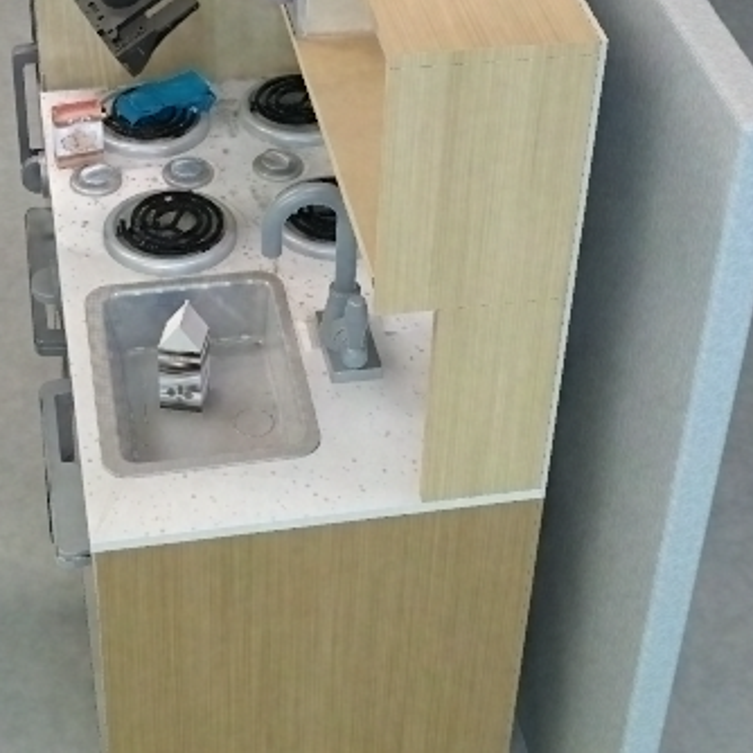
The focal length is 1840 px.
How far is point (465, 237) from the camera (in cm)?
140.5
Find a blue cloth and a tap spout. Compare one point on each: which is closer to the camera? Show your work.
Blue cloth: pixel (136, 109), depth ~ 195.7 cm
Tap spout: pixel (343, 244), depth ~ 164.0 cm
Depths: 164.0 < 195.7
Answer: tap spout
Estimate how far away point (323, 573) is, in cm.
159.3
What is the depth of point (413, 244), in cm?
139.8
